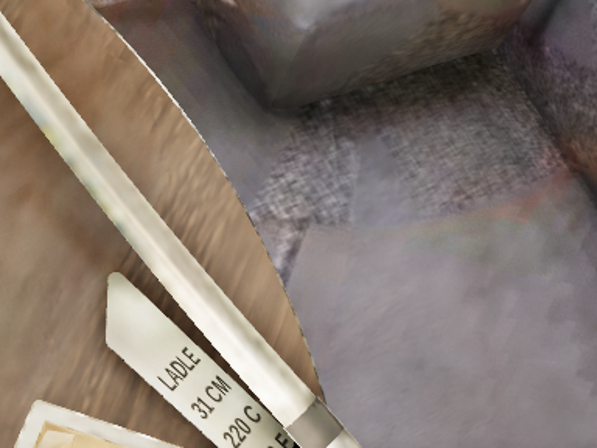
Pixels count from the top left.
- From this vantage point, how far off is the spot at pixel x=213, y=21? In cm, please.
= 116.0
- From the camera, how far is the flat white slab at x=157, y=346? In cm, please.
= 30.9
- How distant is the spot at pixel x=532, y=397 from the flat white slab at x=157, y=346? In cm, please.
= 87.1
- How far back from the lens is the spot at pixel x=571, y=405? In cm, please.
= 109.3
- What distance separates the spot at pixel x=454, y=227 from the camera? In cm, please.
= 115.4
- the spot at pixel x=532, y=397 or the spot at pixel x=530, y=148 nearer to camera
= spot at pixel x=532, y=397
